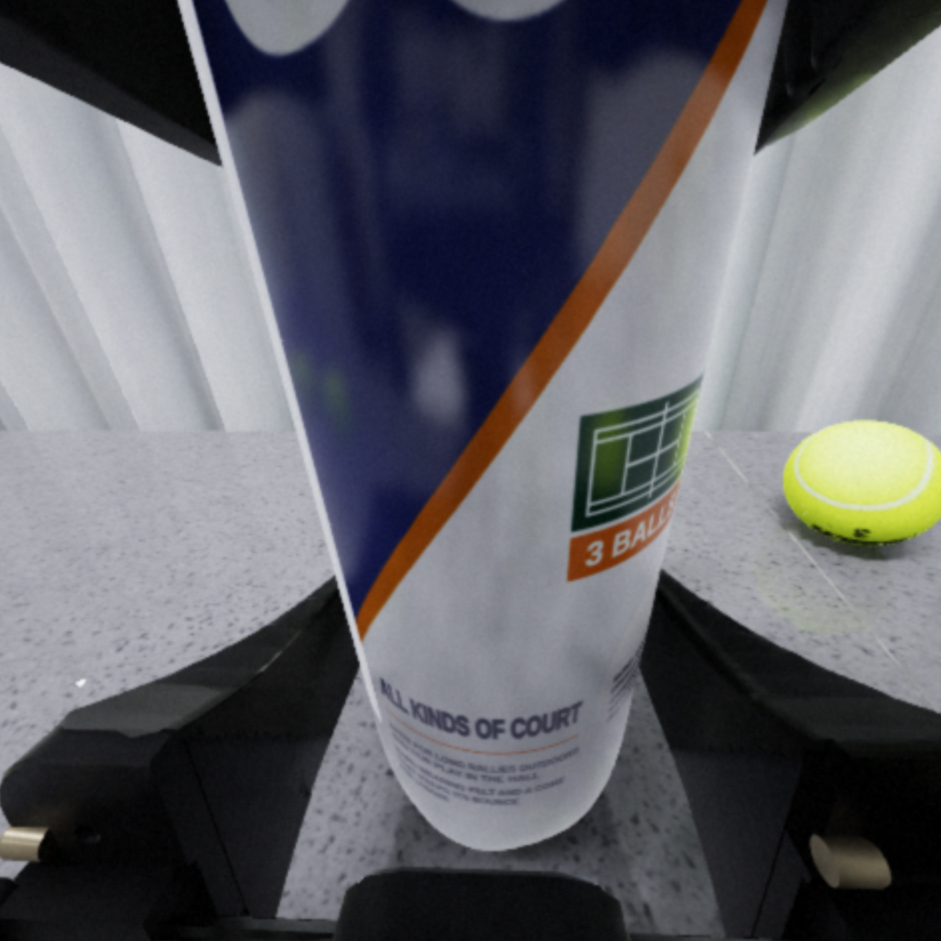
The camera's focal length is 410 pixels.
> How far must I translate sideways so my jaws align with the yellow tennis ball (m)? Positive means left.
-0.175
> What's the approach-axis offset to the yellow tennis ball from the fingertips (m)?
0.087
